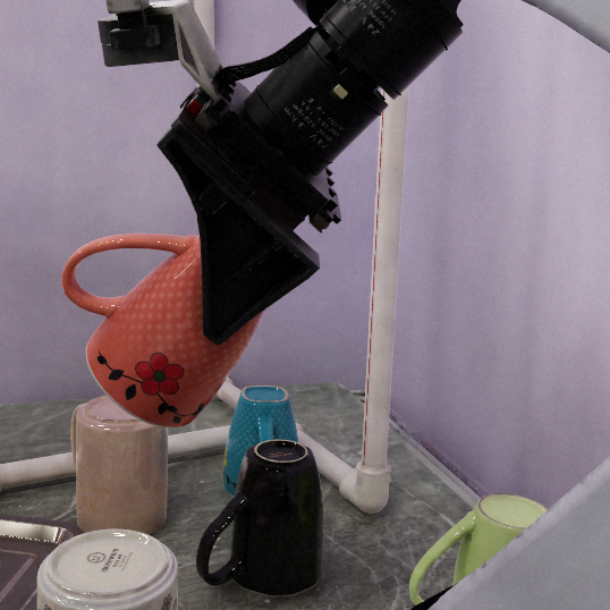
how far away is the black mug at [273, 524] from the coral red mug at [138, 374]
10.6 inches

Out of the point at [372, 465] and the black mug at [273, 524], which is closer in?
The black mug at [273, 524]

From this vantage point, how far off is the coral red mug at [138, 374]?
17.7 inches

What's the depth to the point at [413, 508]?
33.4 inches

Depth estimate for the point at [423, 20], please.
15.0 inches

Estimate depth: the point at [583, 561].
13.3 inches

